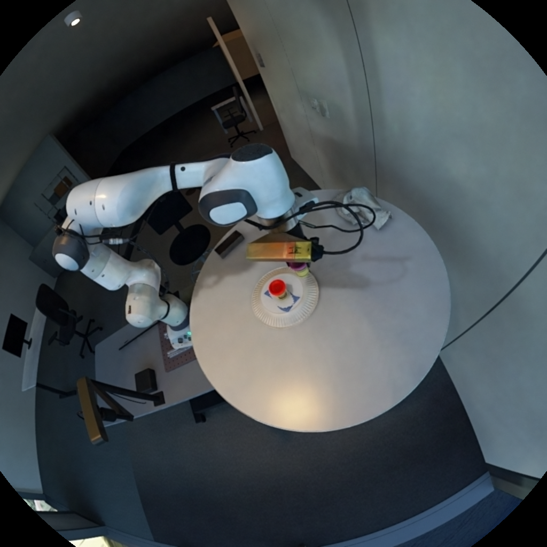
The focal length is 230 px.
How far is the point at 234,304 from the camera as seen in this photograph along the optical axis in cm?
78.9

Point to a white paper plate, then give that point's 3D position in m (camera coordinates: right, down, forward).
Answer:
(266,314), at (-0.022, 0.127, 0.717)

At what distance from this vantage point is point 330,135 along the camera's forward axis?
1517 millimetres

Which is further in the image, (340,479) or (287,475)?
(287,475)

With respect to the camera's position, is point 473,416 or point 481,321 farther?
point 473,416

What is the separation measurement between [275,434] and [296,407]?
1191 mm

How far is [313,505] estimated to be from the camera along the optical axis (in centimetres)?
102.8

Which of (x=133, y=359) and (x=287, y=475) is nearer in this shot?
(x=133, y=359)

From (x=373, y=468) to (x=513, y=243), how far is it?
1.53 m

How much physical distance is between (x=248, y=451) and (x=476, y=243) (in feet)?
6.27

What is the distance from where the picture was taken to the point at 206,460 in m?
1.42

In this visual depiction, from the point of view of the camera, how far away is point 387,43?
0.49 m

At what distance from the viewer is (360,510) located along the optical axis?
2.963ft

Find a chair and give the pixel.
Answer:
(175, 209)

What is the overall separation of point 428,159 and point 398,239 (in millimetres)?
406

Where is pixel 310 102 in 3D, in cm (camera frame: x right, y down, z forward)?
(29.0, -135.2, 148.2)

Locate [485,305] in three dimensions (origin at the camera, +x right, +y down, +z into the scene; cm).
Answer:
(92.4, 14.1, 70.6)

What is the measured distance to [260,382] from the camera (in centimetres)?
61.9

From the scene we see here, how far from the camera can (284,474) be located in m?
1.23

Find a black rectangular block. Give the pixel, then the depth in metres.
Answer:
(227, 246), 0.911 metres
